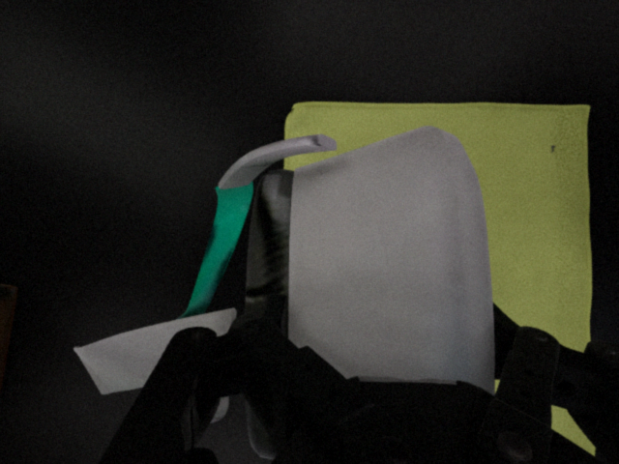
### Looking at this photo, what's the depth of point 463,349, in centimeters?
It's about 11.5 centimeters away.

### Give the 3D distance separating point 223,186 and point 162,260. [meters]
About 0.178 meters, straight-line.

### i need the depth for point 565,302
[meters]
Point 565,302 sits about 0.331 meters away.

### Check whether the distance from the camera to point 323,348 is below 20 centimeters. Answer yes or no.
yes

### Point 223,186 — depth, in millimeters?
Approximately 198 millimeters.

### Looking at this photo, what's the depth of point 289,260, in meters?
Point 289,260 sits about 0.143 meters away.

